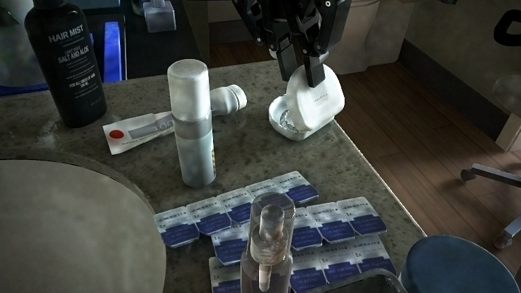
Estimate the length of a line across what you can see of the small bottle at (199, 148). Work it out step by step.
True span ≈ 3.3 cm
Opposite edges: (177, 151), (213, 147)
Span in pixels = √((213 - 177)² + (151 - 147)²) = 36 px
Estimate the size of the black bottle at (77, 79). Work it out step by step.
True span ≈ 13.1 cm
Opposite edges: (49, 9), (94, 122)
Span in pixels = √((94 - 49)² + (122 - 9)²) = 122 px
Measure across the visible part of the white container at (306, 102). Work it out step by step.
True span ≈ 9.2 cm
Opposite edges: (277, 131), (335, 74)
Span in pixels = √((335 - 277)² + (131 - 74)²) = 81 px
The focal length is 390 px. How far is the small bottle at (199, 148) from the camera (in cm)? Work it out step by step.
Distance = focal length · true span / span in pixels = 390 · 3.3 / 36 = 35.8 cm
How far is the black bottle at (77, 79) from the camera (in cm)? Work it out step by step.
Distance = focal length · true span / span in pixels = 390 · 13.1 / 122 = 41.9 cm
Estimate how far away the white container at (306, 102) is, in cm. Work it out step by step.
Distance = focal length · true span / span in pixels = 390 · 9.2 / 81 = 44.3 cm
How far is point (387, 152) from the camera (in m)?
1.80
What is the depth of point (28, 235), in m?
0.45
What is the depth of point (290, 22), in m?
0.38
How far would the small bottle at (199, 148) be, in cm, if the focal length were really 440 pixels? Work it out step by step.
Distance = focal length · true span / span in pixels = 440 · 3.3 / 36 = 40.3 cm
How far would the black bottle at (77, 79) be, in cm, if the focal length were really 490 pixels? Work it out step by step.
Distance = focal length · true span / span in pixels = 490 · 13.1 / 122 = 52.6 cm
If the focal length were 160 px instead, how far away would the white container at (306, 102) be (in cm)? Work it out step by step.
Distance = focal length · true span / span in pixels = 160 · 9.2 / 81 = 18.2 cm
